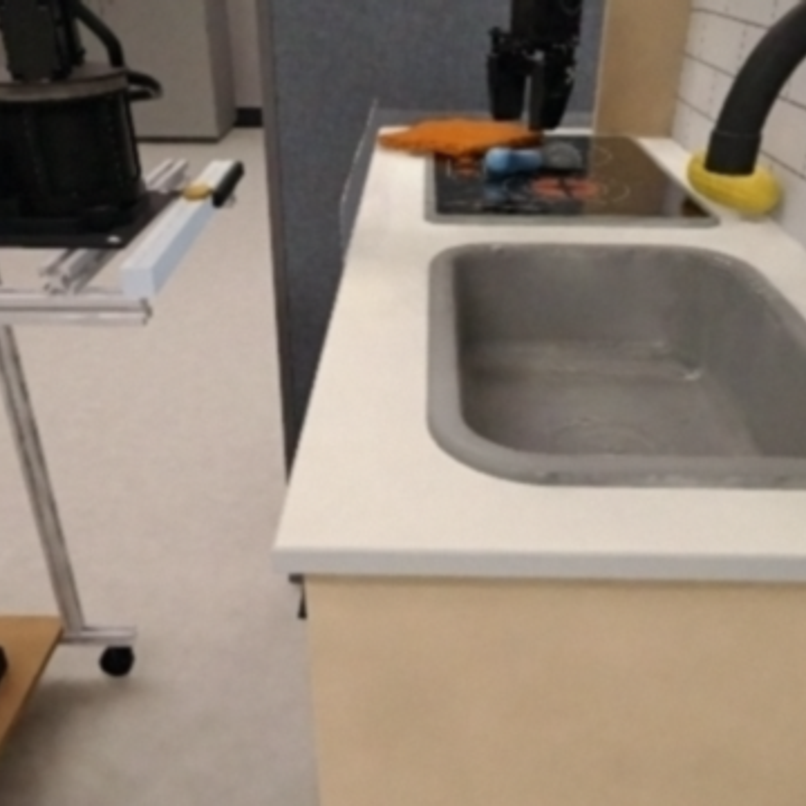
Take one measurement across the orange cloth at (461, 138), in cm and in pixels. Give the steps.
Actual span ~ 12.2 cm
Edges: (389, 132), (525, 144)
Span in pixels = sqrt((525 - 389)**2 + (144 - 132)**2) = 137 px
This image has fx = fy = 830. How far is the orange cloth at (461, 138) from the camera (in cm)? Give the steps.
Distance = focal length * actual span / span in pixels = 830 * 12.2 / 137 = 73.9 cm
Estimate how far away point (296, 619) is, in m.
1.175
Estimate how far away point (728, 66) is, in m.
0.630
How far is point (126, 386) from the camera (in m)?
1.787
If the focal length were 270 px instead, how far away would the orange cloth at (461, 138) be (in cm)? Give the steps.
Distance = focal length * actual span / span in pixels = 270 * 12.2 / 137 = 24.0 cm
